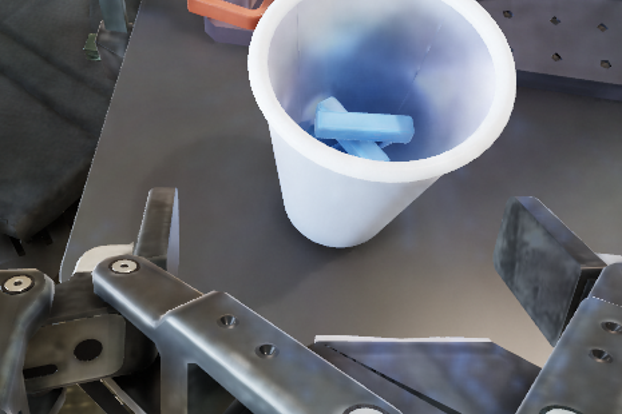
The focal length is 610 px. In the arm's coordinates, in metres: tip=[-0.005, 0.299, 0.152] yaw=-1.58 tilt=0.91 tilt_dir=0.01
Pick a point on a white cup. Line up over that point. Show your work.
White cup: pixel (371, 31)
Where the gripper would land: (296, 314)
Error right in the image ≈ 0.026 m
Error up in the image ≈ 0.093 m
Image right, in the arm's axes = (cos(yaw), sin(yaw)) = (cos(-1.58), sin(-1.58)) = (-0.009, -1.000)
Image up, in the arm's axes = (-sin(yaw), cos(yaw)) = (1.000, -0.009)
Move = error right × image right + error up × image up = 0.026 × (-0.009, -1.000) + 0.093 × (1.000, -0.009) = (0.093, -0.027) m
Target = tip + move = (-0.005, 0.299) + (0.093, -0.027) = (0.088, 0.272) m
Distance to move = √(0.093² + (-0.027)²) = 0.097 m
Lined up before the move (within 0.02 m)? 0.097 ≥ 0.02, so no
